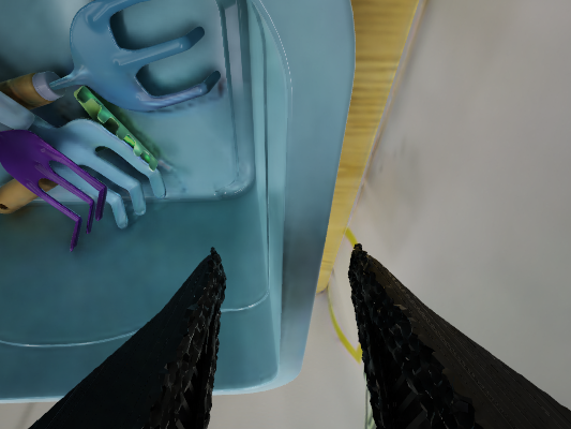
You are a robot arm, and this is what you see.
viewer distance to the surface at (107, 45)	0.178 m
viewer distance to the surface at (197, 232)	0.266 m
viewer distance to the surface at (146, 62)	0.186 m
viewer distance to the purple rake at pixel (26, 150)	0.205 m
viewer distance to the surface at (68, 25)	0.188 m
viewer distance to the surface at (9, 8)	0.179 m
